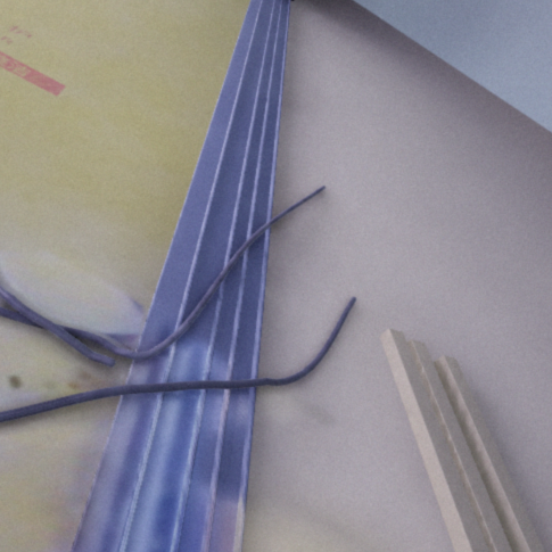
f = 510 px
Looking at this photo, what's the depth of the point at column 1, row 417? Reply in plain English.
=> The scene depth at the point at column 1, row 417 is 423 mm.
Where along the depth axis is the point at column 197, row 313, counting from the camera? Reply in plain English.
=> The point at column 197, row 313 is at a depth of 609 mm.
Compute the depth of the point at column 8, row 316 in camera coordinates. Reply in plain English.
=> The estimated depth of the point at column 8, row 316 from the camera is 489 mm.
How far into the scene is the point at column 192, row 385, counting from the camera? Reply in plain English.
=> Along the camera's viewing axis, the point at column 192, row 385 is 529 mm out.
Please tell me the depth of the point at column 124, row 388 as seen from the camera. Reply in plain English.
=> The estimated depth of the point at column 124, row 388 from the camera is 481 mm.
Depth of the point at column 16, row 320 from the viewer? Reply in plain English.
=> The camera is separated from the point at column 16, row 320 by 493 mm.
